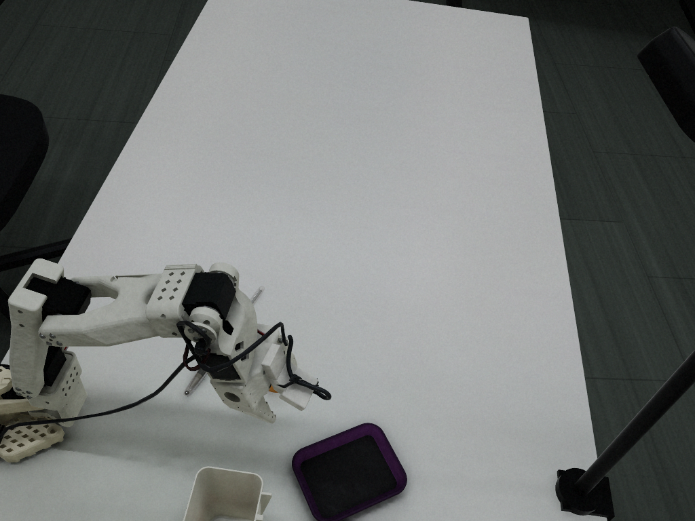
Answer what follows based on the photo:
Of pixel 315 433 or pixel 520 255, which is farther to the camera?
pixel 520 255

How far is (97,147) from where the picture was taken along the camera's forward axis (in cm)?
209.4

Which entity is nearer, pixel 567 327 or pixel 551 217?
pixel 567 327

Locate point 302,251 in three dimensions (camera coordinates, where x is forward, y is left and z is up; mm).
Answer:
(900, 64, 13)

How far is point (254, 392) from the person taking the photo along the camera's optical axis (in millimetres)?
525

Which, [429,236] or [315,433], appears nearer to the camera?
[315,433]

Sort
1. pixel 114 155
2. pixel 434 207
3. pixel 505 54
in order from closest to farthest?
pixel 434 207, pixel 505 54, pixel 114 155

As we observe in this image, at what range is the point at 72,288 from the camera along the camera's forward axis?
1.724ft

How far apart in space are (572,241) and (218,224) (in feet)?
4.629

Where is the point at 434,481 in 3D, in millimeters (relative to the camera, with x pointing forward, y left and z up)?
(692, -94, -242)

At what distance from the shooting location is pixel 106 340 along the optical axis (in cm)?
49.4

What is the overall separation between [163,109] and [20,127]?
50.4 centimetres

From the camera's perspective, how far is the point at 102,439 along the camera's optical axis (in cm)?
68.9

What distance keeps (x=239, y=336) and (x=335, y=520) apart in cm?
25.7

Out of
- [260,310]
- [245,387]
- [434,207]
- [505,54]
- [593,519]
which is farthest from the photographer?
[505,54]

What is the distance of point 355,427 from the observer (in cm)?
70.7

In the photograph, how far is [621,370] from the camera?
169.3cm

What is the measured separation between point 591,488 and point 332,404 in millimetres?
294

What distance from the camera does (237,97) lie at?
1.131 meters

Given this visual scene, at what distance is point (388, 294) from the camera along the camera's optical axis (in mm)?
861

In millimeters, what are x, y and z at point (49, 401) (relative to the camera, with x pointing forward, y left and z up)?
(608, 285, -135)

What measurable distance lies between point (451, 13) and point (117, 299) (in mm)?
1156

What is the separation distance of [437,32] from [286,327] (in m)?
0.832
